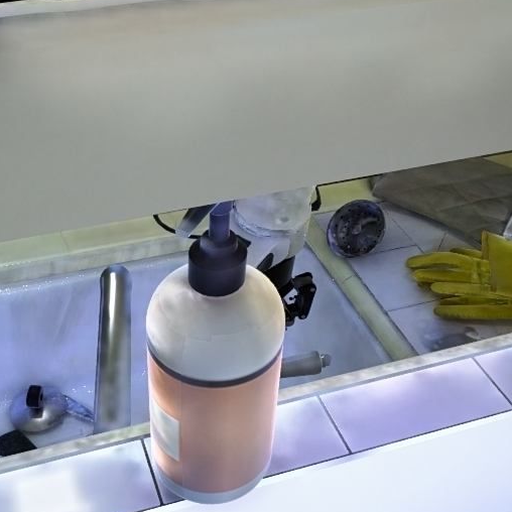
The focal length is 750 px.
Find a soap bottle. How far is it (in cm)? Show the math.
Pixel: (230, 441)
Edges: (148, 383), (279, 385)
Span in the image = √((279 - 148)² + (385 - 383)²) = 131 px
Physical span ≈ 6.3 cm
Distance = focal length · physical span / span in the image = 750 · 6.3 / 131 = 36.1 cm
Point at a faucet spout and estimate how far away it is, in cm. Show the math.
Pixel: (115, 326)
Edges: (96, 350), (131, 350)
Span in the image = 131 - 96 = 35 px
Physical span ≈ 2.8 cm
Distance = focal length · physical span / span in the image = 750 · 2.8 / 35 = 60.0 cm
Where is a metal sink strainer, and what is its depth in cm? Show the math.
Pixel: (365, 221)
Edges: (327, 243), (383, 214)
Span in the image = √((383 - 327)² + (243 - 214)²) = 63 px
Physical span ≈ 8.6 cm
Distance = focal length · physical span / span in the image = 750 · 8.6 / 63 = 102.4 cm
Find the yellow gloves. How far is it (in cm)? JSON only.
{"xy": [504, 264], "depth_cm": 94.8}
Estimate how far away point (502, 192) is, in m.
1.11
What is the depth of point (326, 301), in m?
1.01
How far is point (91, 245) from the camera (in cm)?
101.4
